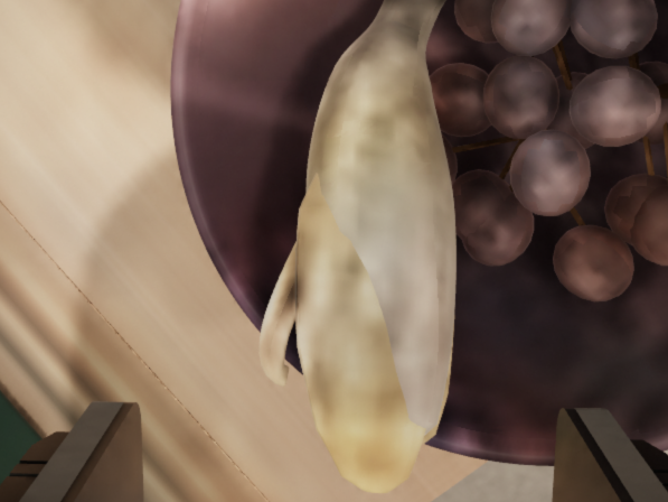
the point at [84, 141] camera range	28.8cm
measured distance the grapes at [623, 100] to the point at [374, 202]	6.0cm
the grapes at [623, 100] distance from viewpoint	21.1cm
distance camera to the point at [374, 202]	20.4cm
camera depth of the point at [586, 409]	14.7cm
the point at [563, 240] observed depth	23.7cm
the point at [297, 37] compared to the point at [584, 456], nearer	the point at [584, 456]
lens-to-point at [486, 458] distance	21.6cm
